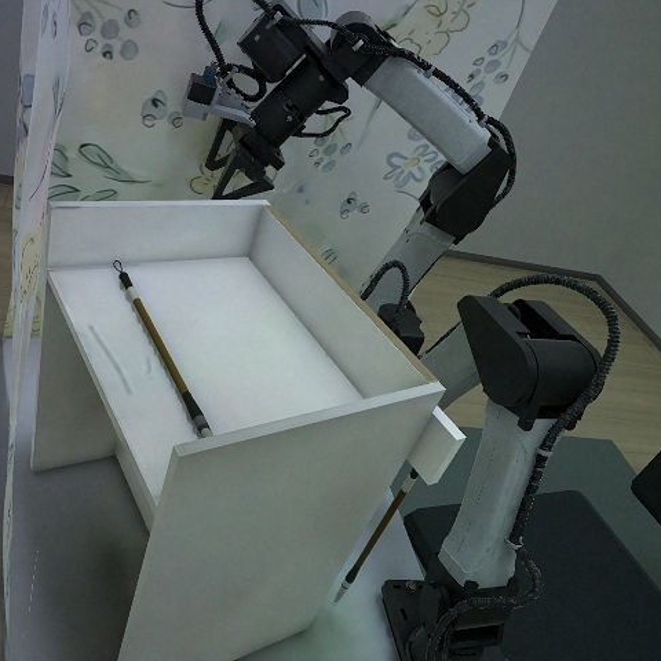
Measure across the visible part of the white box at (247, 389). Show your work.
Real span ≈ 49.3 cm
Endpoints: (247, 200), (247, 654)
Span in pixels = 654 - 200 = 454 px
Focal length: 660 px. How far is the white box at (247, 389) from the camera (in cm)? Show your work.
Depth = focal length × real span / span in pixels = 660 × 49.3 / 454 = 71.7 cm
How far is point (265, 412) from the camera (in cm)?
56.9
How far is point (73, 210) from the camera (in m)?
0.628
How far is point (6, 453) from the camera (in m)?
0.854
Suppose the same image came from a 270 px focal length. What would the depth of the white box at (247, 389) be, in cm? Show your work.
Depth = focal length × real span / span in pixels = 270 × 49.3 / 454 = 29.3 cm
